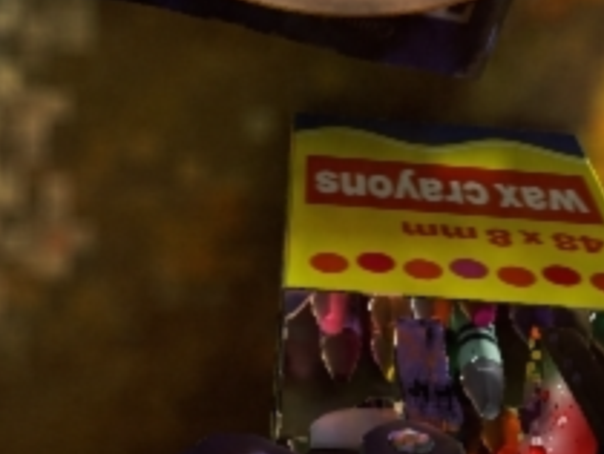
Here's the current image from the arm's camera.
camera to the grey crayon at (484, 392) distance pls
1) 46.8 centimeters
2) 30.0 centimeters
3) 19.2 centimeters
3
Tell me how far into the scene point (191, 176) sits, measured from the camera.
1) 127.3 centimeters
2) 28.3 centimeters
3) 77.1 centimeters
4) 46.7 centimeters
2
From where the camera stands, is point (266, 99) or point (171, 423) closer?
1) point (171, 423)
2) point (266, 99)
2
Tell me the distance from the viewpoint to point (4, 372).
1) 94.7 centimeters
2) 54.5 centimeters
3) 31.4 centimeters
3
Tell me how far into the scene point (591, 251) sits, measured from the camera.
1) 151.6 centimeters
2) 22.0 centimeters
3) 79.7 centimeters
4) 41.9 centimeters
2
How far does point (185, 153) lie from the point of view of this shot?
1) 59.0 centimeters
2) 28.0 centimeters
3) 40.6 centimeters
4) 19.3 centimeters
2
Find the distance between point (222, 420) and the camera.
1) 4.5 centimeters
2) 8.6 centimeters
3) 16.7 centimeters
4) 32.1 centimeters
4
